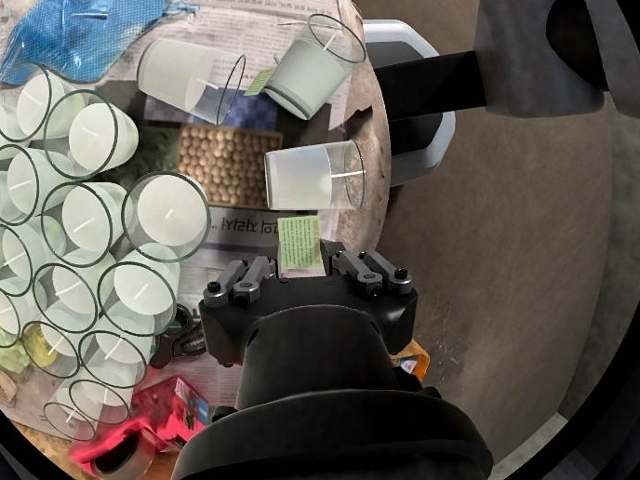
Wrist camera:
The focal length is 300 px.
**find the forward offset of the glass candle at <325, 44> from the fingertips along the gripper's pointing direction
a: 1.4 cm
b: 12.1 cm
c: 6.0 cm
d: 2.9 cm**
d

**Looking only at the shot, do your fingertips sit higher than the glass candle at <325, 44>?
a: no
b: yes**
a

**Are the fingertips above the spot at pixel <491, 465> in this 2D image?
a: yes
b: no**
a

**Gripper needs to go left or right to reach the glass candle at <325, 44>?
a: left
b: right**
b

